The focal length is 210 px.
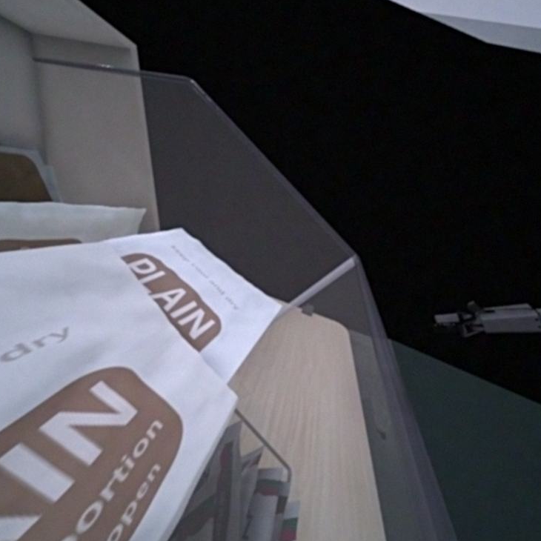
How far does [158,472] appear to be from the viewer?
0.03 metres

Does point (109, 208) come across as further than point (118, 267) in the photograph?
Yes

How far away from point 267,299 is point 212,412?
0.159ft

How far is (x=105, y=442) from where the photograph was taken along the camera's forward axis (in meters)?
0.03

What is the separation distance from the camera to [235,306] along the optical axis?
0.07 m

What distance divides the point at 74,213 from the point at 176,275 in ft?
0.14

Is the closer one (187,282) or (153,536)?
(153,536)

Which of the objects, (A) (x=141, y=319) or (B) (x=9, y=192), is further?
(B) (x=9, y=192)

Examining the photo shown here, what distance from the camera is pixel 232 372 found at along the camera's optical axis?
0.05 m

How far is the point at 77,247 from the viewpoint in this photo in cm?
3.4

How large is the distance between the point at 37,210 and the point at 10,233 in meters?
0.01

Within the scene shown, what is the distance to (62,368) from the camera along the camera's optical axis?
1.03 inches

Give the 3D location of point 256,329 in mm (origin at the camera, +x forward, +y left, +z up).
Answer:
(71, 7, -20)

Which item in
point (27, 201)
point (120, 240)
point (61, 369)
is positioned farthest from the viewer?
point (27, 201)

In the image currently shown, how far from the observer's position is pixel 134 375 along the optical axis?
0.110ft

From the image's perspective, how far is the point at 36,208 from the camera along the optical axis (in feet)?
0.20

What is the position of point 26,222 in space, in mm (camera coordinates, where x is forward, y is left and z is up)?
(59, 75, 14)

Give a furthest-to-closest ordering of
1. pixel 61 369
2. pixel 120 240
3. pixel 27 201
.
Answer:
pixel 27 201, pixel 120 240, pixel 61 369

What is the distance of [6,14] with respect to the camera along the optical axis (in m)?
0.08

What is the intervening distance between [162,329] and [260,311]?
0.137 ft

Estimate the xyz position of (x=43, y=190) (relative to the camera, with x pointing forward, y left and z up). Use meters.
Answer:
(0.089, 0.105, 0.036)

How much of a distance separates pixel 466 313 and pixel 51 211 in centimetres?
85.8
